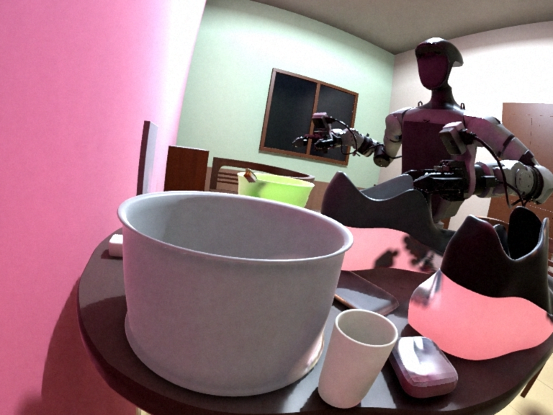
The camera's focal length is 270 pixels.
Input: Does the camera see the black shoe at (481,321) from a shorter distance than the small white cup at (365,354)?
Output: nope
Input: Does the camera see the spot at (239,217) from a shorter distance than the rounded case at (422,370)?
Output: nope
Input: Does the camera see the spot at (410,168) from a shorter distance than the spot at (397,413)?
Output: nope
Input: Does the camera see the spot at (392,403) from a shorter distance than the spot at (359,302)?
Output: yep
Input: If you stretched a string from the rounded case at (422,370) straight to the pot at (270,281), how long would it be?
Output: Roughly 13.2 cm in a straight line.
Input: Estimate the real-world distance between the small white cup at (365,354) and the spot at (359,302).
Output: approx 15.0 cm
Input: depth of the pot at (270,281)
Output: Roughly 12.7 cm.
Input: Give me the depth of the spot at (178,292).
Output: The spot at (178,292) sits about 12.4 cm away.
